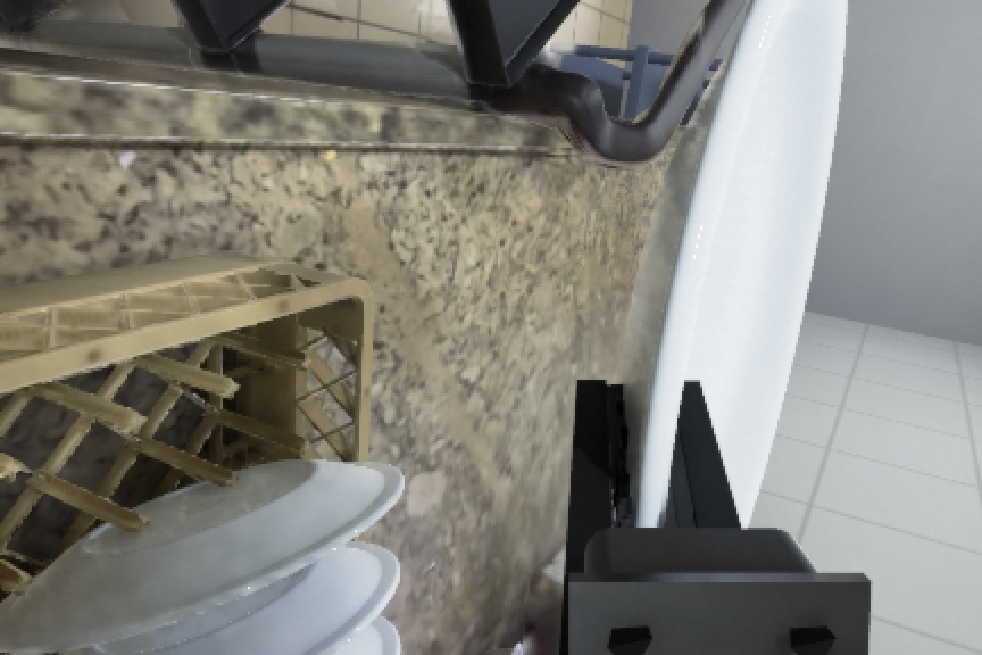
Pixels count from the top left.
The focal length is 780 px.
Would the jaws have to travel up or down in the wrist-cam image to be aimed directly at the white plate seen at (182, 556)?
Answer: Down.
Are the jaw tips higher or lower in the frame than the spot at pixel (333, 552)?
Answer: Higher.
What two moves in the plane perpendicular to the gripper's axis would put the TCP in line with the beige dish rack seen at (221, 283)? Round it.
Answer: Left: 22 cm, down: 9 cm.
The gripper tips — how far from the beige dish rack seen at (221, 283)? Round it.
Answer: 34 cm.
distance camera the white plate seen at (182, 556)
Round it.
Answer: 35 cm.
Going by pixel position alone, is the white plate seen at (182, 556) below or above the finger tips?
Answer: Below.
